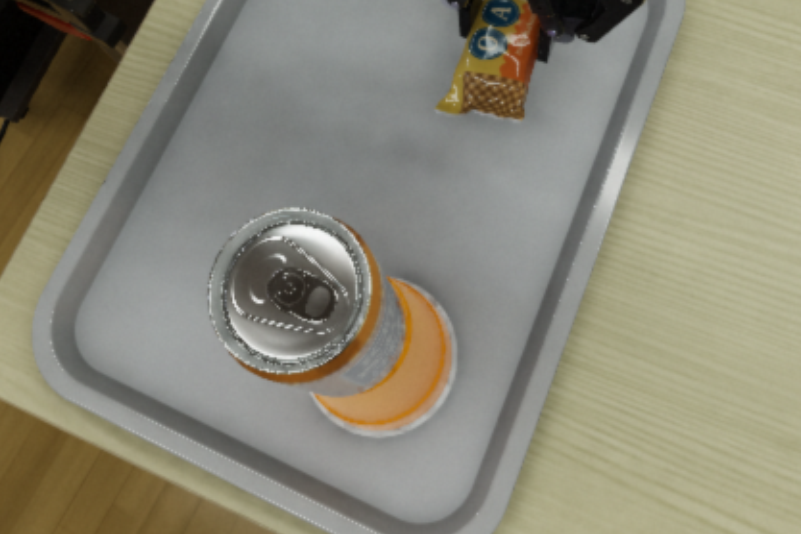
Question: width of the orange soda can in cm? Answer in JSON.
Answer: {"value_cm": 6}

